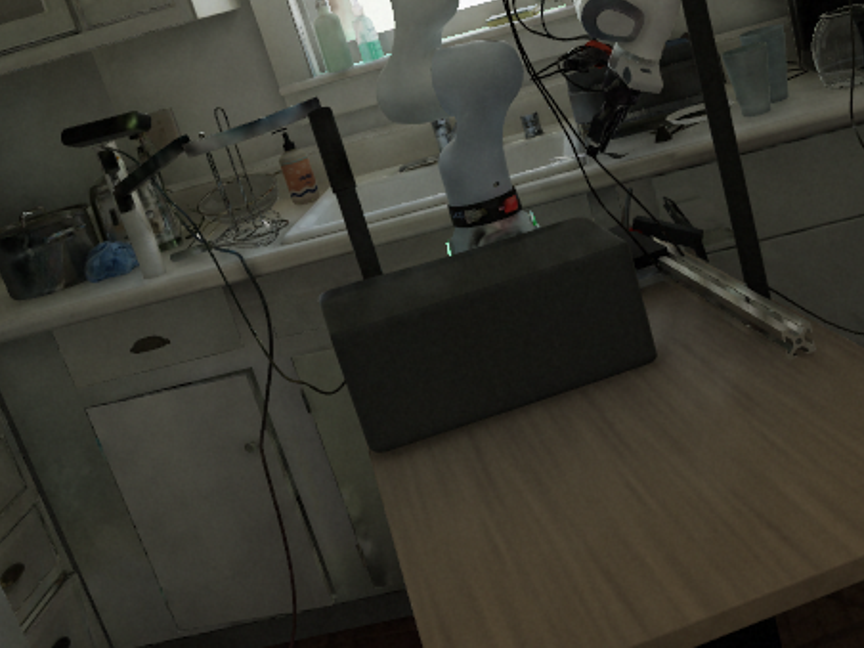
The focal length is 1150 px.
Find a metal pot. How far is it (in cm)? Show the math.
Position in the image: (58, 249)
Endpoints: (39, 227), (61, 290)
Apparent span = √((61 - 39)² + (290 - 227)²) = 67 px
Physical span ≈ 14.1 cm
Distance from the camera = focal length · physical span / apparent span = 1150 · 14.1 / 67 = 242.0 cm
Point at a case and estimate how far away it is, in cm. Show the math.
Position in the image: (501, 360)
Endpoints: (344, 375), (638, 277)
Apparent span = √((638 - 344)² + (375 - 277)²) = 310 px
Physical span ≈ 40.3 cm
Distance from the camera = focal length · physical span / apparent span = 1150 · 40.3 / 310 = 149.5 cm
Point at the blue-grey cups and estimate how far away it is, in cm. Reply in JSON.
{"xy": [748, 83], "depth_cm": 221.5}
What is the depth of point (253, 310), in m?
2.334
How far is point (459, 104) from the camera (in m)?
1.817
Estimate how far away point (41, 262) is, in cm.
245.2
